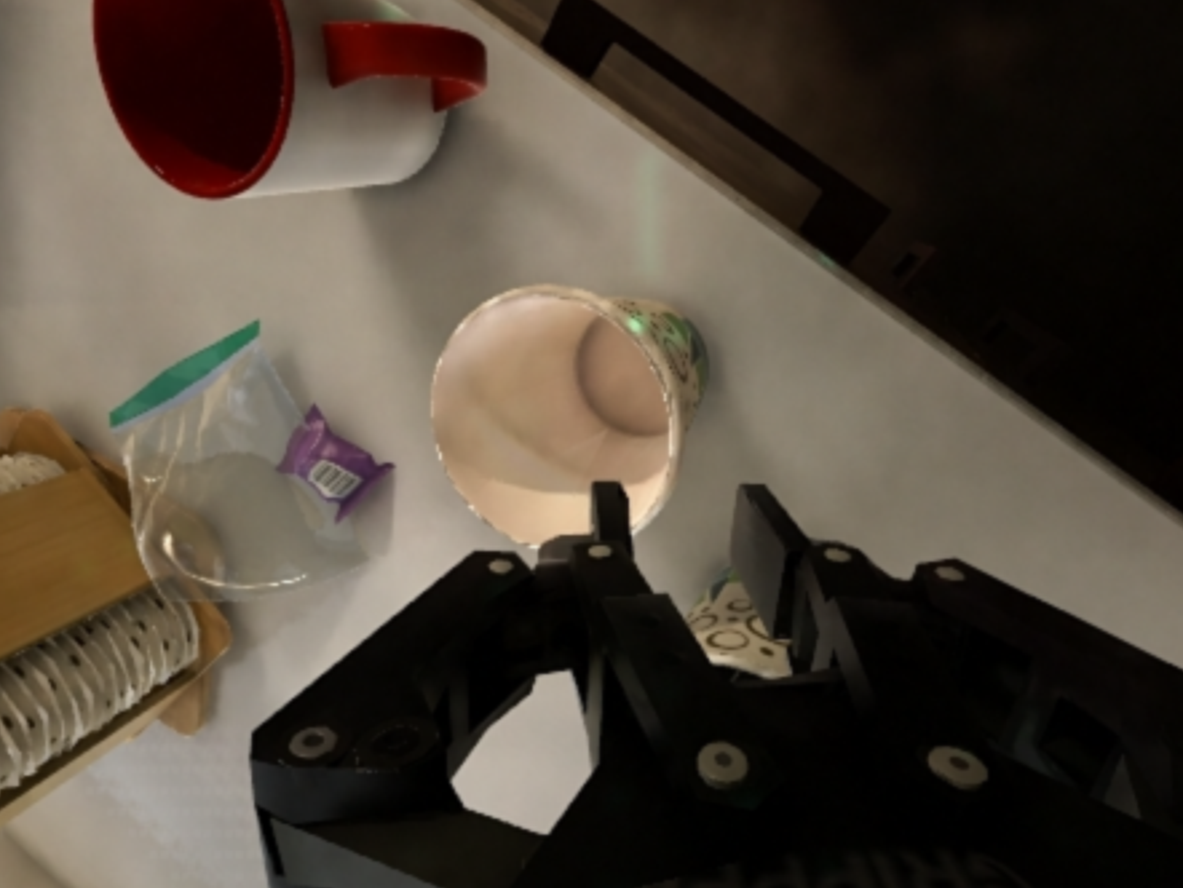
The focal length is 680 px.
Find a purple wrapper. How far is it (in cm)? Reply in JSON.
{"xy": [351, 474], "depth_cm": 39.7}
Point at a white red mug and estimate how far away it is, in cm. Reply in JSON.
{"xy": [250, 121], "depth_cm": 29.4}
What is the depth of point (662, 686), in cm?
8.5
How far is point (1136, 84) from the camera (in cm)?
84.1
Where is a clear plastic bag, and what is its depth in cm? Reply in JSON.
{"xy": [252, 509], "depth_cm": 41.2}
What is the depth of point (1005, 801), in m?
0.07
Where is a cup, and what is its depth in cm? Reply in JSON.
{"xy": [560, 357], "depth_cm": 30.1}
